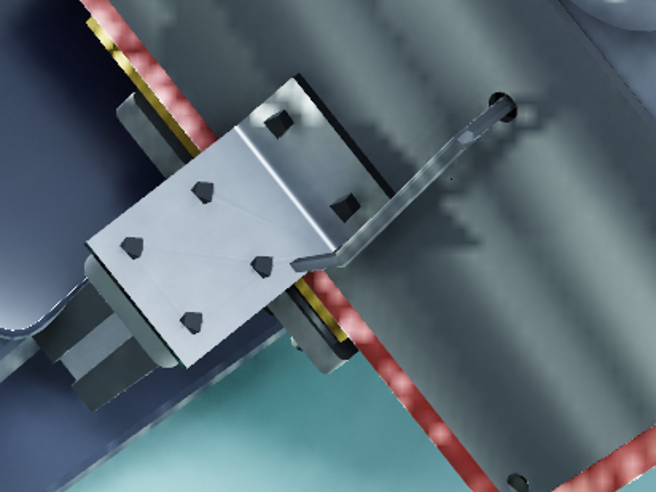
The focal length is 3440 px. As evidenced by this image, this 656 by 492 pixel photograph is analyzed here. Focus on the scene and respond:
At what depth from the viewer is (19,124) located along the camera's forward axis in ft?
2.14

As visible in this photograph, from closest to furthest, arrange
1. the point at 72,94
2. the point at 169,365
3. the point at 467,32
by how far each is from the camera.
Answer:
1. the point at 467,32
2. the point at 169,365
3. the point at 72,94

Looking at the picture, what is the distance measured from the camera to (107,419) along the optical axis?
685 millimetres

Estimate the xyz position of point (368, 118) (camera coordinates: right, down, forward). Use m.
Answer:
(0.007, -0.021, 0.572)

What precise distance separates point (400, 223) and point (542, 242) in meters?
0.03

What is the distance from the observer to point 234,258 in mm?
581

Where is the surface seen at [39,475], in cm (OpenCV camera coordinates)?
(-5.7, 4.6, 68.3)

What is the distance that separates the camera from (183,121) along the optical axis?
1.958ft

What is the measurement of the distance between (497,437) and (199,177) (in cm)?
6.8

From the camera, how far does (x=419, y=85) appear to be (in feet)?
1.85

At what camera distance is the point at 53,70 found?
2.144ft

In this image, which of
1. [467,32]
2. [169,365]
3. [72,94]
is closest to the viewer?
[467,32]

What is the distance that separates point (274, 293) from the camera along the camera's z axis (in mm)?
582

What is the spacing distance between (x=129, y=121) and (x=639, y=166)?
106mm

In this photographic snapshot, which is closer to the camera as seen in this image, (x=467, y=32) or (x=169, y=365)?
(x=467, y=32)

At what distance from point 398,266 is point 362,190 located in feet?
0.05

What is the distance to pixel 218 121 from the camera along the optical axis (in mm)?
592

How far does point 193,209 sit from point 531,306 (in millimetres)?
60

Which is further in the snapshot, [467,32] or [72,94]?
[72,94]

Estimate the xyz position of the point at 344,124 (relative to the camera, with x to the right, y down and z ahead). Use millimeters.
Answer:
(3, -20, 576)

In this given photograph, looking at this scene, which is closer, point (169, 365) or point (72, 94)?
point (169, 365)

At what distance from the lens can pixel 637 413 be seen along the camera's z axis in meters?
0.57

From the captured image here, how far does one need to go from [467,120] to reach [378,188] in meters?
0.02
